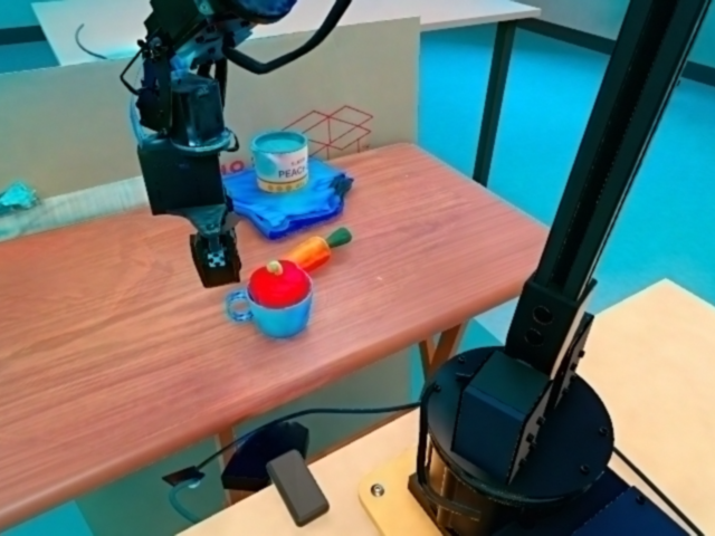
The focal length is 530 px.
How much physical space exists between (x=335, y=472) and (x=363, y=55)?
53.3 cm

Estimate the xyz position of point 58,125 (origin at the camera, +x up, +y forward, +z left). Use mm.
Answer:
(146, 545, 307)

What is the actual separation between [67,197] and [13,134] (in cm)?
7.9

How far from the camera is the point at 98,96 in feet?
1.81

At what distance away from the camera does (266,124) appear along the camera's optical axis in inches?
26.03

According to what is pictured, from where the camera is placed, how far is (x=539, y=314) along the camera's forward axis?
0.23 metres

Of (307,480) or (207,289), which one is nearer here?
(307,480)

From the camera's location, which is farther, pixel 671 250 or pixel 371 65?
pixel 671 250

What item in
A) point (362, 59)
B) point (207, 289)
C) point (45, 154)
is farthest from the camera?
point (362, 59)

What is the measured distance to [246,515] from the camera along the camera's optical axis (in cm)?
33.4

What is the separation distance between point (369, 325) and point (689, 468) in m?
0.26

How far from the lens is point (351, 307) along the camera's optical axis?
48.1 centimetres

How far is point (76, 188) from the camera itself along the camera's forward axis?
58.0 centimetres

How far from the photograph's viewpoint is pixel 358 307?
481mm

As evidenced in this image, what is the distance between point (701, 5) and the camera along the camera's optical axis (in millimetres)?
148

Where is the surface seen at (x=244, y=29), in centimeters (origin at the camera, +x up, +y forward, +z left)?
(12.9, 28.5, 6.1)

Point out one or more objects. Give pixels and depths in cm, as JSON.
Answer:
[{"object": "blue cup", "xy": [292, 315], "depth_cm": 42.2}, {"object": "blue folded cloth", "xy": [280, 210], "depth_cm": 57.4}, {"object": "orange carrot", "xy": [313, 259], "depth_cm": 50.8}, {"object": "can", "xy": [279, 174], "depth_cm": 59.9}, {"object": "red bell pepper", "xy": [279, 276], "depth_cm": 42.3}]

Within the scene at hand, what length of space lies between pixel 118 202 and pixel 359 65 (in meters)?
0.35
